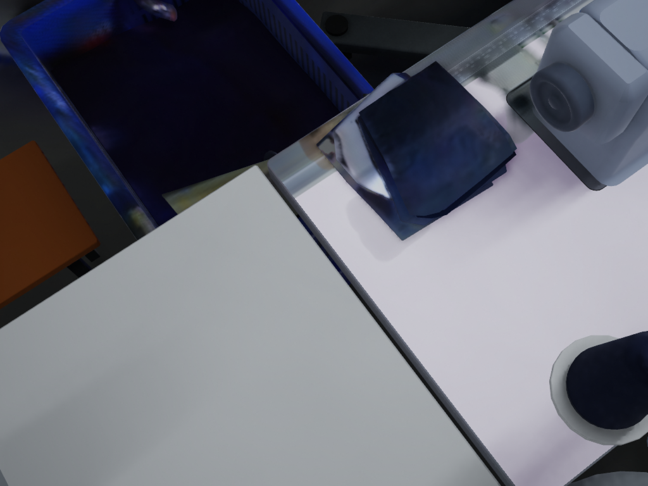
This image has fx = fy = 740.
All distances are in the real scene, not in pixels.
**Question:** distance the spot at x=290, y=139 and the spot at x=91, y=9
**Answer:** 0.44 meters

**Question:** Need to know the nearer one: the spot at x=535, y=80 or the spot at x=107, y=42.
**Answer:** the spot at x=535, y=80

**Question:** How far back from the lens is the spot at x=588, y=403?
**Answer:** 0.57 meters

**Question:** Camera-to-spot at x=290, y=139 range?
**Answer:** 1.25 meters

